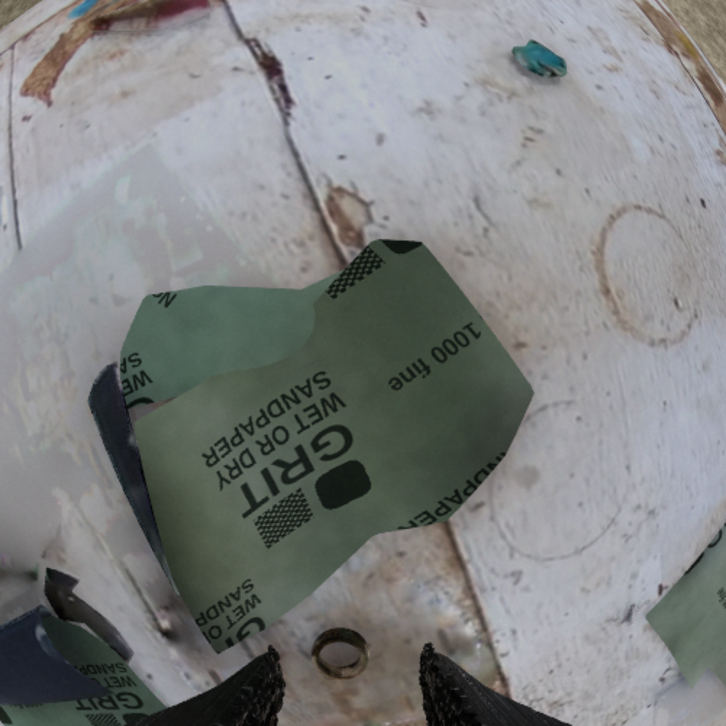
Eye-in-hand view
1. Between the rough turquoise stone at (545, 67) and the curled green sandpaper at (284, 483), how far is it in cm? Return JSON.
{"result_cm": 17.6}
2. Please determine how far apart the spot at (100, 667) and the smaller dark ring at (341, 633) are. Report lengths in cm. Return JSON.
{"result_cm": 10.6}
3. What's the distance to the folded green sandpaper at (61, 706) from the camera position in cm? Return JSON.
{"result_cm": 11.2}
